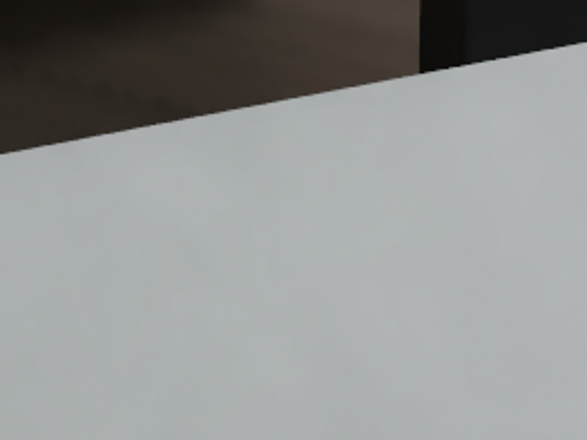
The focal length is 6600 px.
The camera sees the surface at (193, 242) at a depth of 1.5 meters.
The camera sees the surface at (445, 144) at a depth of 1.5 meters.
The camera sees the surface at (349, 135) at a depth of 1.5 meters.
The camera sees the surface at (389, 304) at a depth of 1.5 meters.
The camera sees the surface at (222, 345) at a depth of 1.4 meters.
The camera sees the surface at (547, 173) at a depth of 1.5 meters.
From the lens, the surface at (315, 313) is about 1.5 meters away.
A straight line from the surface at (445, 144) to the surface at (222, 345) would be 0.1 meters long.
